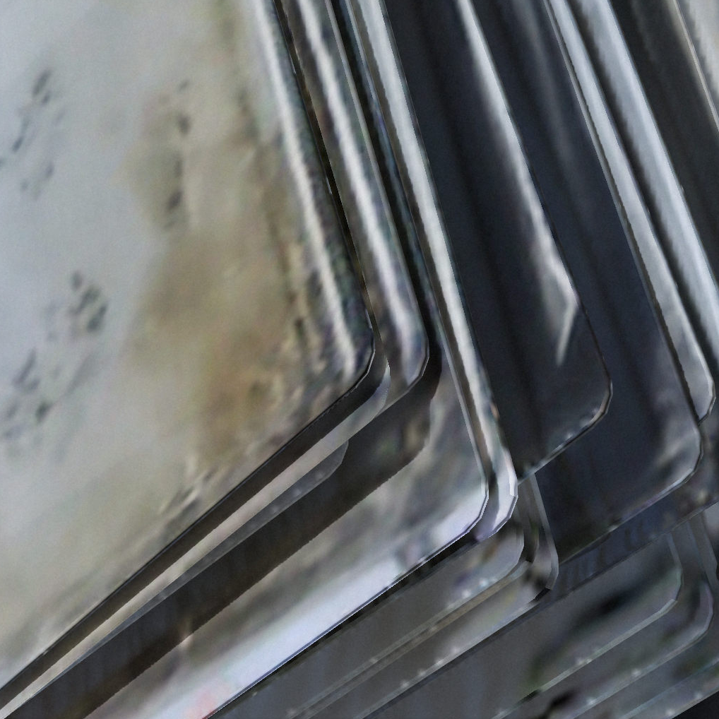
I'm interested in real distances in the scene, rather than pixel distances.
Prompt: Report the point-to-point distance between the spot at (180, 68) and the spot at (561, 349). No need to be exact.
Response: They're about 0.12 meters apart.

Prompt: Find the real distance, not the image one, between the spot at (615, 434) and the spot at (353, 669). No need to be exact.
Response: roughly 0.09 meters

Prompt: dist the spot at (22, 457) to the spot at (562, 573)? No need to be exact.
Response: About 0.14 meters, straight-line.

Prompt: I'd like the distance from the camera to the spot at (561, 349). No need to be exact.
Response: About 0.43 meters.

